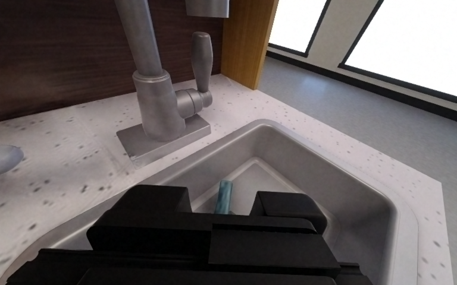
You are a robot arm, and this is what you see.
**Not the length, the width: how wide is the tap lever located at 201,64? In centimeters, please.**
2.0 cm

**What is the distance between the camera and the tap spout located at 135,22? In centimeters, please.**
9.0 cm

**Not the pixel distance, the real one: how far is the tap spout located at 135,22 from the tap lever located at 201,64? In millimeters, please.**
57 mm

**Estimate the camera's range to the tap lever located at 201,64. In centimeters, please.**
13.7 cm

